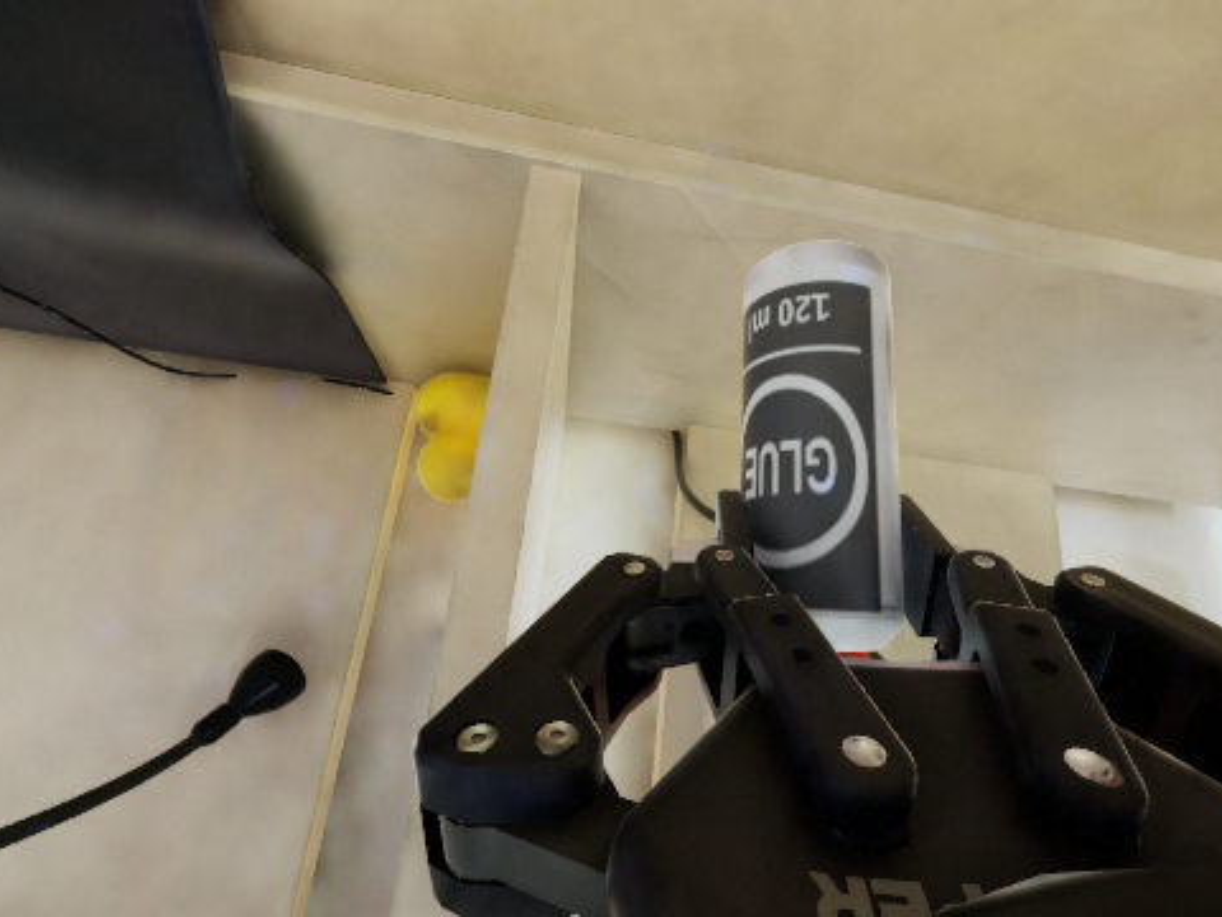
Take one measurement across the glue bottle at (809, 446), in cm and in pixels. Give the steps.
Actual size ≈ 3.9 cm
Endpoints: (741, 450), (895, 443)
Apparent size = √((895 - 741)² + (450 - 443)²) = 154 px
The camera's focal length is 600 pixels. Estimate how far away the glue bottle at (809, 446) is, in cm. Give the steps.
Depth = focal length × actual size / apparent size = 600 × 3.9 / 154 = 15.2 cm
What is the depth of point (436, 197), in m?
0.233
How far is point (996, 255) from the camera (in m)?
0.239
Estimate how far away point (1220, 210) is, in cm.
23.0
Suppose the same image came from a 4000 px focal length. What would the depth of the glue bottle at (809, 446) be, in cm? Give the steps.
Depth = focal length × actual size / apparent size = 4000 × 3.9 / 154 = 101.3 cm
